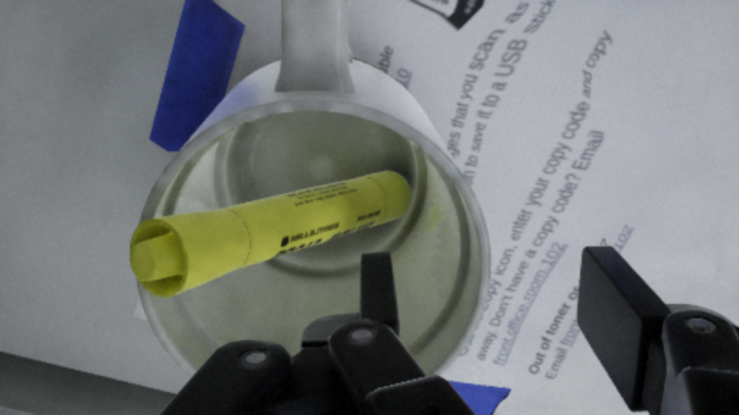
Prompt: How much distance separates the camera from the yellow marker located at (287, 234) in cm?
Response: 18.6 centimeters

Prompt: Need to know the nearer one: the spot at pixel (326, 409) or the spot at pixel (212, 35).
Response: The spot at pixel (326, 409)

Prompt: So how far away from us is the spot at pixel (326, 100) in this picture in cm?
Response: 15.5 centimeters

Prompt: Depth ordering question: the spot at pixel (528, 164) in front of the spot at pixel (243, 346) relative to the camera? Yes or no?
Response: No

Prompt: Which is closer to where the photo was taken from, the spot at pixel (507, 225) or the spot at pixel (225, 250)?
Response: The spot at pixel (225, 250)

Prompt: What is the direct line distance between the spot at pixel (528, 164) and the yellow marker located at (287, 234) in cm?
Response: 13.4 centimeters

